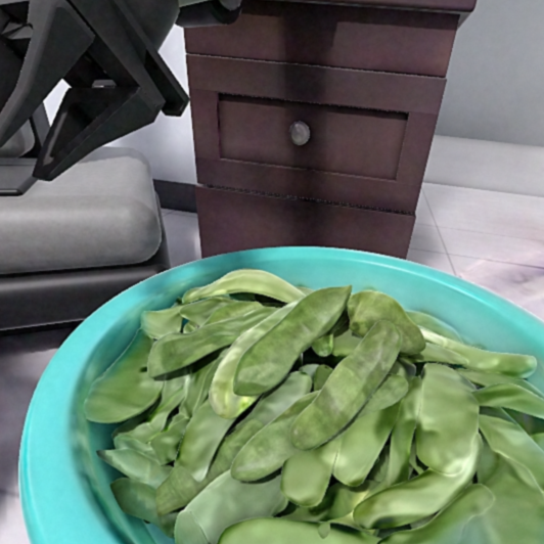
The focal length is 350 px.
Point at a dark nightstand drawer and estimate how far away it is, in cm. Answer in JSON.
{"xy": [338, 157], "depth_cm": 53.1}
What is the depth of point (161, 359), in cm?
24.0
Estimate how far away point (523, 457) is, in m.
0.226
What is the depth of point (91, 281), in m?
0.430
